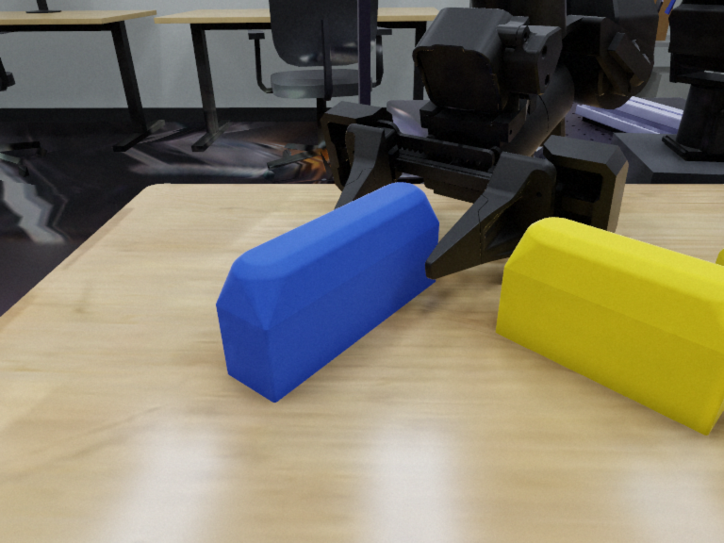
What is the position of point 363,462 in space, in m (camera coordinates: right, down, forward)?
(0.001, 0.070, 0.195)

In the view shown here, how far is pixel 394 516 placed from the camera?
0.577 feet

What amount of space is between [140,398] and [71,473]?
0.04 metres

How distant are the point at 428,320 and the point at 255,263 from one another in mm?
106

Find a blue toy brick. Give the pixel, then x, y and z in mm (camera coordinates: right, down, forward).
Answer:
[337,299], at (-11, 12, 236)

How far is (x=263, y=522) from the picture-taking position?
0.17 metres

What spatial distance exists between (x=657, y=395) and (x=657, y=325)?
3.1cm

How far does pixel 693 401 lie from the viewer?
203 millimetres

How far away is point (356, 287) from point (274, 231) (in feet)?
0.48

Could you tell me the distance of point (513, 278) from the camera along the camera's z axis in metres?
0.24

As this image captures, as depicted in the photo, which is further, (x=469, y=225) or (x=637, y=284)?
(x=469, y=225)

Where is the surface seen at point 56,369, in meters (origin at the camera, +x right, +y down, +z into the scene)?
(-0.141, 0.045, 0.244)

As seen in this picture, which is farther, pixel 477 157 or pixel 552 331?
pixel 477 157

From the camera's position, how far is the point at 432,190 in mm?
439

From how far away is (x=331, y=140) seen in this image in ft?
1.17

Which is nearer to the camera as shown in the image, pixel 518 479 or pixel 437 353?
pixel 518 479

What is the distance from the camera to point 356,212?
0.25 m

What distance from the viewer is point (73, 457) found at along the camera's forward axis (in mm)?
199
